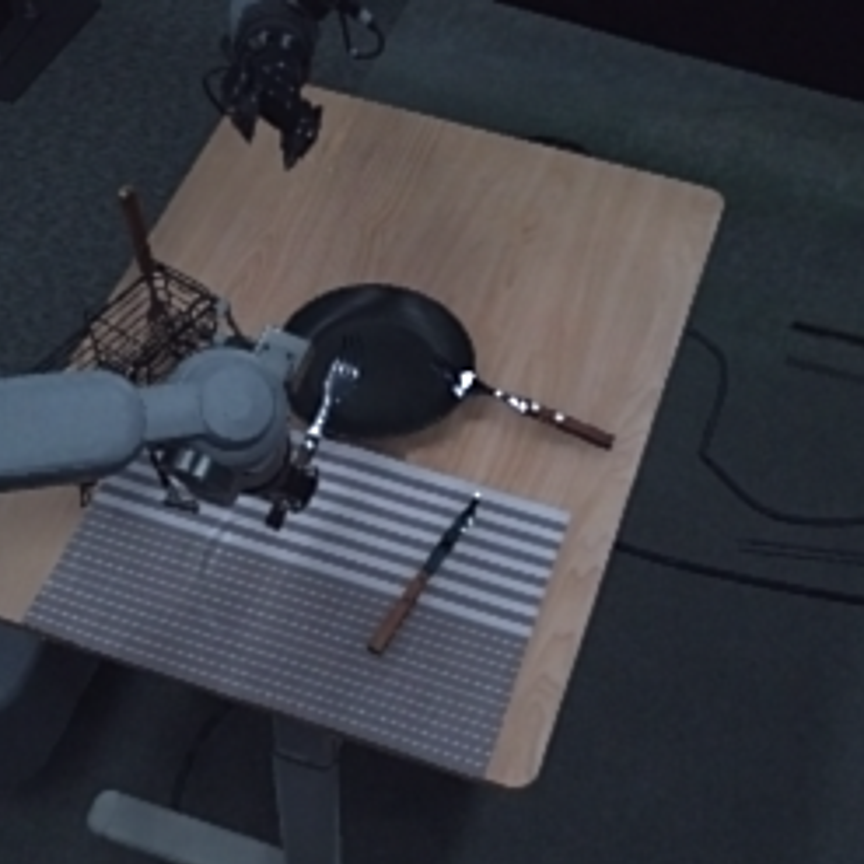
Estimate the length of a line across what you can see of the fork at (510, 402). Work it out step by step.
Physical size ≈ 20.3 cm
Edges: (430, 365), (612, 449)
Size in the image = √((612 - 430)² + (449 - 365)²) = 200 px
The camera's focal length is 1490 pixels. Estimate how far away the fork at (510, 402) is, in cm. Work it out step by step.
Depth = focal length × physical size / size in the image = 1490 × 20.3 / 200 = 151.2 cm
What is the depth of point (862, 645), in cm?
209.3
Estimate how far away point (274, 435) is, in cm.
108.4
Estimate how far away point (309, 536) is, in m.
1.455
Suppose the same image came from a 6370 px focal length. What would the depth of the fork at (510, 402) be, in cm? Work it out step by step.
Depth = focal length × physical size / size in the image = 6370 × 20.3 / 200 = 646.6 cm
